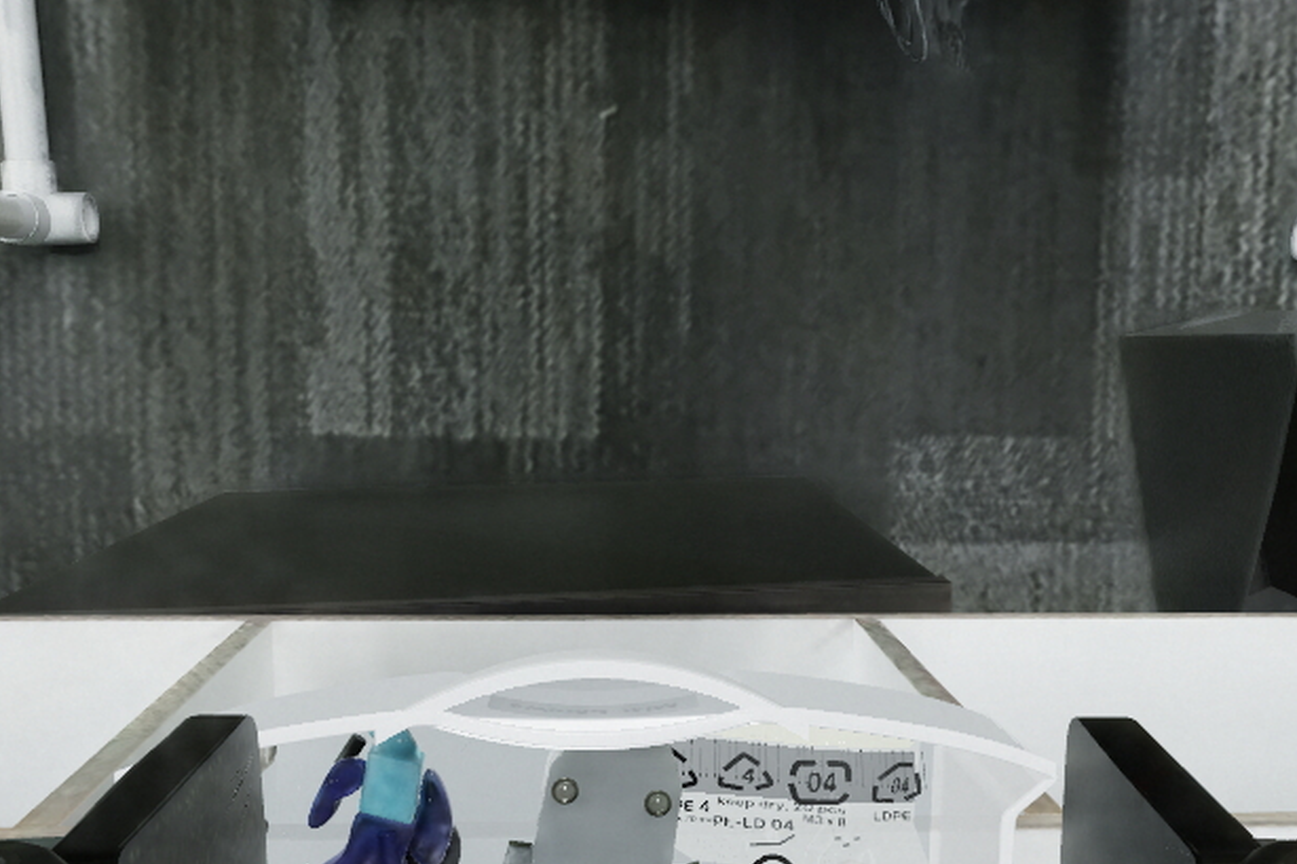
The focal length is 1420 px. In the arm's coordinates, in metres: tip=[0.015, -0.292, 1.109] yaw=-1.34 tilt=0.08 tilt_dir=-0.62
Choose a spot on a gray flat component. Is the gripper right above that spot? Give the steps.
Gray flat component: at (605, 799)
Spot straight below the gripper: (600, 384)
Error right in the picture ~ -0.006 m
Error up in the picture ~ -0.042 m
Picture right, in the arm's axes = (cos(yaw), sin(yaw)) = (cos(-1.34), sin(-1.34)) = (0.229, -0.973)
Picture up, in the arm's axes = (-sin(yaw), cos(yaw)) = (0.973, 0.229)
Move = error right * picture right + error up * picture up = -0.006 * (0.229, -0.973) + (-0.042) * (0.973, 0.229) = (-0.042, -0.004) m
New position = tip + move = (0.015, -0.292) + (-0.042, -0.004) = (-0.027, -0.296) m
Length of the move = sqrt((-0.042)**2 + (-0.004)**2) = 0.042 m
Lined up (within 0.02 m)? 0.042 >= 0.02, so no
